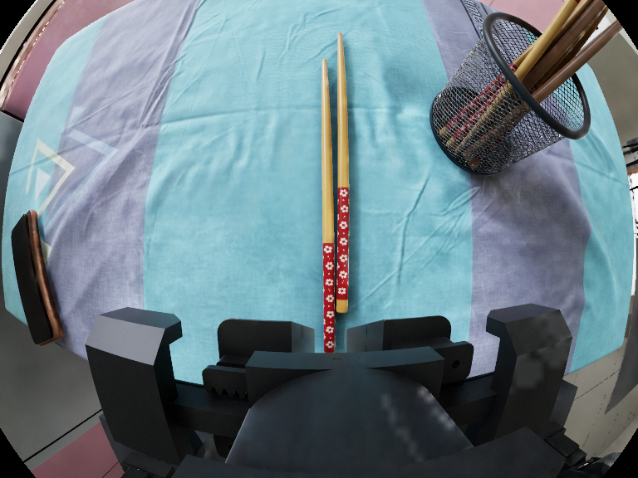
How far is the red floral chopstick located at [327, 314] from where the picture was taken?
164 mm

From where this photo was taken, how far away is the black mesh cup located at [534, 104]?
81 mm

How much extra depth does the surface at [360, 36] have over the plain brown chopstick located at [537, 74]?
89 mm

